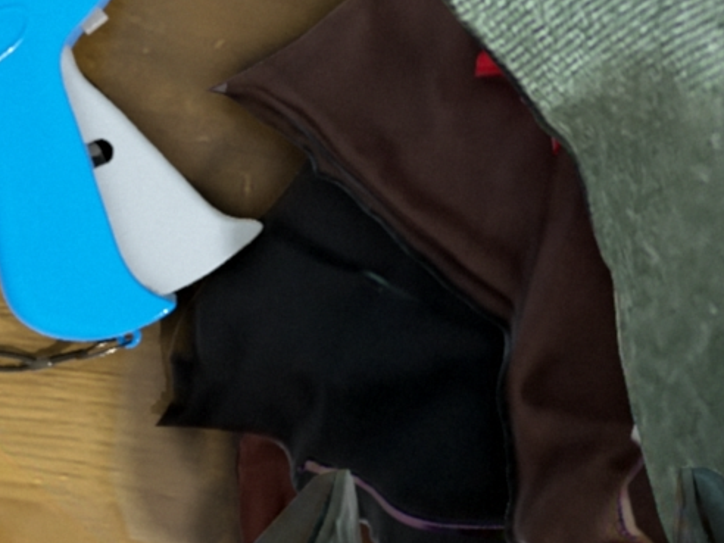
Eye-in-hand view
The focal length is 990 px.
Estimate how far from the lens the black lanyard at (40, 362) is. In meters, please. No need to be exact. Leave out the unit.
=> 0.35
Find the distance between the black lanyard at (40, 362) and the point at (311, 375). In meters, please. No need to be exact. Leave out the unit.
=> 0.09
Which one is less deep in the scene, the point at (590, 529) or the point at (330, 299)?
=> point at (590, 529)
